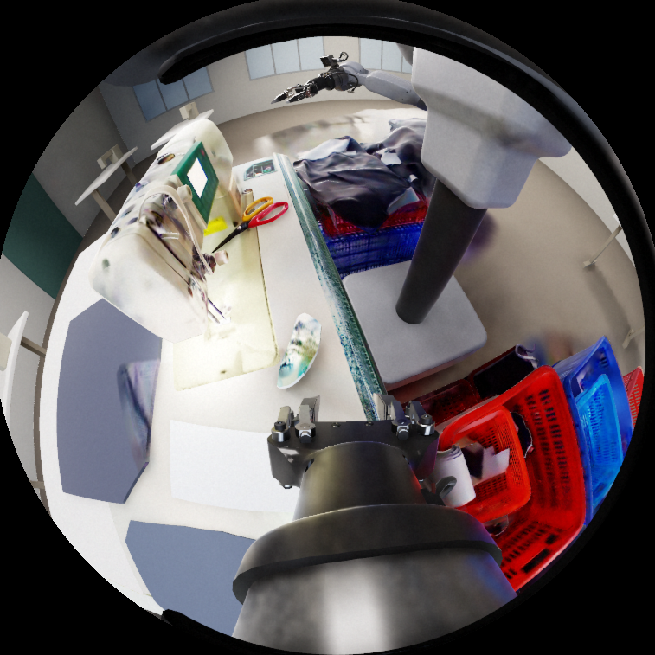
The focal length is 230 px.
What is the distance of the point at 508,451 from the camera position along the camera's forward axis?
459mm

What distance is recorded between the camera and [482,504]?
1.433 ft

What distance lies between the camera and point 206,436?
26.6 cm

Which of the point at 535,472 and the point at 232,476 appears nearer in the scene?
the point at 232,476

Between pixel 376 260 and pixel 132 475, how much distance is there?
1.22 meters

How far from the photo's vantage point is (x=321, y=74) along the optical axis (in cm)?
40.1

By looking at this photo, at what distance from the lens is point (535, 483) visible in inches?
17.57

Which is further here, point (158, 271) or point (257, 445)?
point (257, 445)

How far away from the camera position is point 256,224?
0.43 metres

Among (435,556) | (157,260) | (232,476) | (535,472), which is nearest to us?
(435,556)

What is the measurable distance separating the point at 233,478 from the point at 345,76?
3.318 ft

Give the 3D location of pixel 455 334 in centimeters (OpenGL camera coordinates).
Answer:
(49.0, -2.6, -79.4)

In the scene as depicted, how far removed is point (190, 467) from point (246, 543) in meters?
0.13

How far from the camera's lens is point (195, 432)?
269 mm

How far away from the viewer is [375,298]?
0.88 metres

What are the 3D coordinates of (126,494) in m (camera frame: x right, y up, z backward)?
(-0.338, -0.280, -0.208)

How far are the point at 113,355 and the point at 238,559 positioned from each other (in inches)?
16.69
